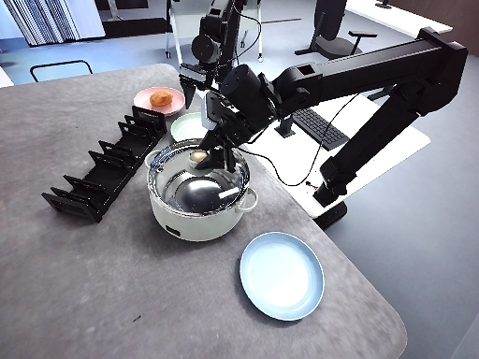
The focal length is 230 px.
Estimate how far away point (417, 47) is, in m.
0.363
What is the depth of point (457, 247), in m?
1.536
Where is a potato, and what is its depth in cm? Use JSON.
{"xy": [164, 98], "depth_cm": 88.1}
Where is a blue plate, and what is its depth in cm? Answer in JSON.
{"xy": [297, 280], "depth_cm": 54.0}
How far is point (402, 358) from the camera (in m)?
1.101
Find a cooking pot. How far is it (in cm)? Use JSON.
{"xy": [225, 223], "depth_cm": 53.2}
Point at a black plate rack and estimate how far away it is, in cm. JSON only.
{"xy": [116, 173], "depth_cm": 67.8}
